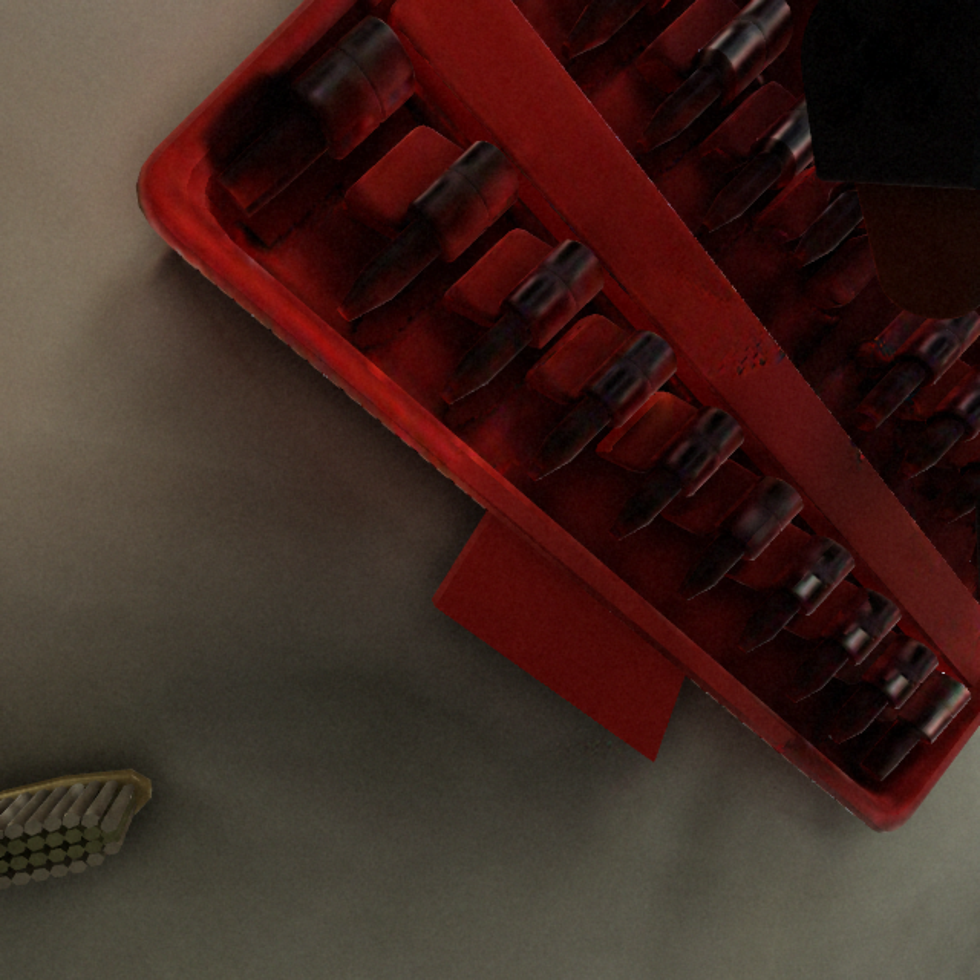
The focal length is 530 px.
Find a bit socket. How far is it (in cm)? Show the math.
Pixel: (574, 279)
Opposite edges: (444, 400), (592, 252)
Apparent span = √((592 - 444)² + (400 - 252)²) = 209 px
Real span ≈ 3.9 cm
Distance = focal length × real span / apparent span = 530 × 3.9 / 209 = 9.9 cm
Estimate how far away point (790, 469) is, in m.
0.128
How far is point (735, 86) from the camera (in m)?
0.104
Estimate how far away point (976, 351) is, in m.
0.146
